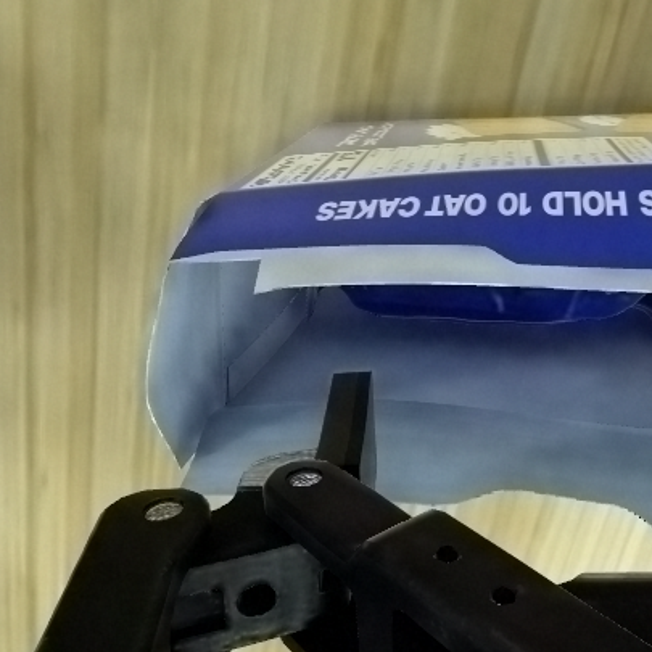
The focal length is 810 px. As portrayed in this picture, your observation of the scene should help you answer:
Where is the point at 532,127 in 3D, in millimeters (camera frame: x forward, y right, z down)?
(257, 66, -63)

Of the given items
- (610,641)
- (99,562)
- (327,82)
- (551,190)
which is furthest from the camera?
(327,82)

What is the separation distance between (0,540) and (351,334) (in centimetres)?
25.6

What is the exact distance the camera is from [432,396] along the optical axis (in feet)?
0.712

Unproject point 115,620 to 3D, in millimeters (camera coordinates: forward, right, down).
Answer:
(89, -22, 32)

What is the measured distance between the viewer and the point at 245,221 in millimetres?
184

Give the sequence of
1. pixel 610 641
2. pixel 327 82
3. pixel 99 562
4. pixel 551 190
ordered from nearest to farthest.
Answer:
pixel 610 641, pixel 99 562, pixel 551 190, pixel 327 82

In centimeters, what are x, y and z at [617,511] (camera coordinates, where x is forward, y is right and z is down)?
(35.7, 13.4, 8.5)

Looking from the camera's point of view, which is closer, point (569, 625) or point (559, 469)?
point (569, 625)

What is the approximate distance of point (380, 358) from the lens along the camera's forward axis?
253mm

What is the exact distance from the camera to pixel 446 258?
0.529ft

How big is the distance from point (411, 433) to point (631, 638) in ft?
0.404

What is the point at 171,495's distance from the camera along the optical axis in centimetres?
11.2

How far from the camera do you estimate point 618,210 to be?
16.7 cm

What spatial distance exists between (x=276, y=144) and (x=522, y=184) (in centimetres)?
17.0

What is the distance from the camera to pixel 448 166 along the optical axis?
0.197m

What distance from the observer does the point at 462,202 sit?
17.7 cm

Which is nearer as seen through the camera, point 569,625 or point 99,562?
point 569,625

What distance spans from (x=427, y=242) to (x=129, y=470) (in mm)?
279

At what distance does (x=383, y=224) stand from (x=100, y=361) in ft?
0.798

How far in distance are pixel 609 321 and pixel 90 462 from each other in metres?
0.256

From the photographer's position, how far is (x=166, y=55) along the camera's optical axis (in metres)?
0.329
